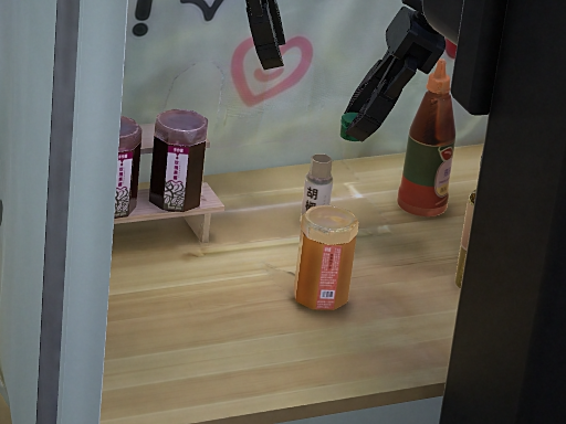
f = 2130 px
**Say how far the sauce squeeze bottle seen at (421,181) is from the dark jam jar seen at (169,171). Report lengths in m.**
0.37 metres

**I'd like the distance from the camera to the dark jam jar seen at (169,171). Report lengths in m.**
2.68 metres

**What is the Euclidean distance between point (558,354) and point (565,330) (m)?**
0.03 metres

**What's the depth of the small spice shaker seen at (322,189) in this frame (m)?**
2.79 metres

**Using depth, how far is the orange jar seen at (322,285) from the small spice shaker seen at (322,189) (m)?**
0.21 metres

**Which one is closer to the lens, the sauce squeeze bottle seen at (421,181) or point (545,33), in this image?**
point (545,33)

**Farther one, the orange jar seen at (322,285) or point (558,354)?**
the orange jar seen at (322,285)

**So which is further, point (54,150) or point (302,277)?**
point (302,277)

